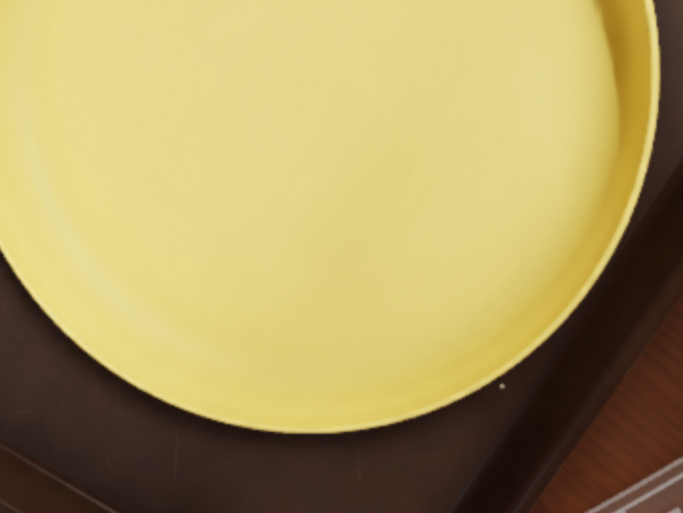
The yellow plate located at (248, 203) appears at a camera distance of 33 cm.
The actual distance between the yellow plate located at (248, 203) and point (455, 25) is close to 7 cm.
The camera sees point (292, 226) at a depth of 33 cm.
